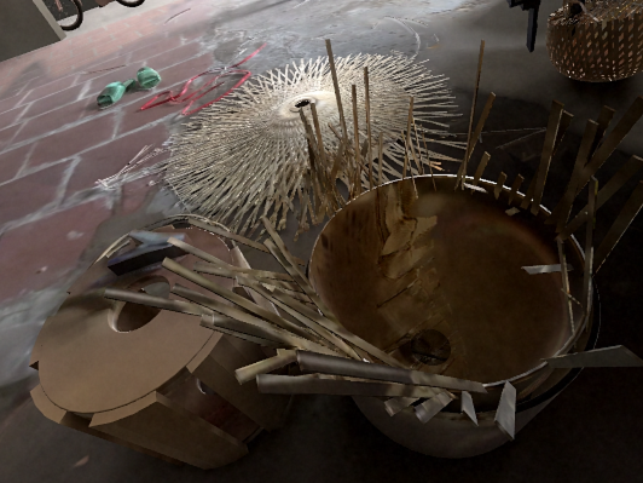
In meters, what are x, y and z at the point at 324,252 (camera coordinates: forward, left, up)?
(0.305, -0.003, -0.009)

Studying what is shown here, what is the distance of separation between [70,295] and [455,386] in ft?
1.12

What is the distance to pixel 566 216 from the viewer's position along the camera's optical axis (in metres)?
0.23

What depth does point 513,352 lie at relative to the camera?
0.32m

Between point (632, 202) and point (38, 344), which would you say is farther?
point (38, 344)

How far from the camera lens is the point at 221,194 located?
657 mm

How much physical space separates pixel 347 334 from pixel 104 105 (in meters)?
1.45

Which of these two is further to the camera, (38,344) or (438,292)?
(438,292)

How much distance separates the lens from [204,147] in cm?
79.8

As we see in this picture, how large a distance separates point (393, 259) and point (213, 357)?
226 mm

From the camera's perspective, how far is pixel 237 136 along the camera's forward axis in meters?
0.78

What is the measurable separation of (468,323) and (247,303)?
11.09 inches

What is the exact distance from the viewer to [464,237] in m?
0.35

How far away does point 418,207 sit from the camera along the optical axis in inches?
13.49

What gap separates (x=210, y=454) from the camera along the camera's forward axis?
0.32m

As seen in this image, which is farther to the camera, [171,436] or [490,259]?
[490,259]

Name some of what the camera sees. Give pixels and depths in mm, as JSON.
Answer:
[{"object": "green slipper", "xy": [109, 93], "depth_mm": 1221}]

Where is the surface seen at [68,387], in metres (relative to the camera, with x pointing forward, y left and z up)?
(0.248, 0.189, -0.109)
